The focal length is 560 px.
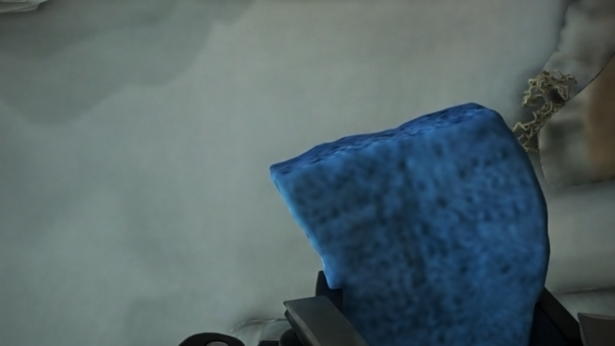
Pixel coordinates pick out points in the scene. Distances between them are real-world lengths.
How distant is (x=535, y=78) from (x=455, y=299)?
224 mm

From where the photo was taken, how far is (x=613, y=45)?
1.059 ft

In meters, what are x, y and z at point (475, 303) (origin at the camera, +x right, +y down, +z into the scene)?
(0.044, 0.034, 0.146)

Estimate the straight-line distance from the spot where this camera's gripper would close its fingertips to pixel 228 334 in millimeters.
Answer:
233

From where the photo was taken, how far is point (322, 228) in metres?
0.143

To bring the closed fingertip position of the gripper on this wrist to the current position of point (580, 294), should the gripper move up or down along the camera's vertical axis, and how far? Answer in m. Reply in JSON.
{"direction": "down", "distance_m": 0.037}

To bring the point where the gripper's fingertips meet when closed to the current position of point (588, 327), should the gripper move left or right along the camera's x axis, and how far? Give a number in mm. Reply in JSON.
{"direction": "right", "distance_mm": 21}

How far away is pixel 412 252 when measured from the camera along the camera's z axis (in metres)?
0.146

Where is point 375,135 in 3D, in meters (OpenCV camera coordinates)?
(0.018, -0.010, 0.150)

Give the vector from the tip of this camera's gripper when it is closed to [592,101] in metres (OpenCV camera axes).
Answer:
(0.124, -0.078, 0.147)

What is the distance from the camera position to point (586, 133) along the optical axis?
31.8 cm

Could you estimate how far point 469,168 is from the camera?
0.141m

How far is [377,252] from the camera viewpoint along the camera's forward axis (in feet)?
0.479

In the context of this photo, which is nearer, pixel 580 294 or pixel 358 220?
pixel 358 220

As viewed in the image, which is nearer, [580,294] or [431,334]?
[431,334]

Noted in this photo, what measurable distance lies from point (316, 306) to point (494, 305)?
0.187 ft

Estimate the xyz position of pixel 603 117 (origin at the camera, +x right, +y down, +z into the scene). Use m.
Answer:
(0.166, -0.031, 0.315)

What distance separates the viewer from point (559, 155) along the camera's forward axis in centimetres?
32.0

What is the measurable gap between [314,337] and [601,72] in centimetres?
28.0

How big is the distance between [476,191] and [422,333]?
0.134ft

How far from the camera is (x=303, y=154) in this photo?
15.3cm

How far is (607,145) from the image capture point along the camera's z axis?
1.050ft

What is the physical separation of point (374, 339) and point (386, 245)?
26 millimetres

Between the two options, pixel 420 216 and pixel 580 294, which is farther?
pixel 580 294
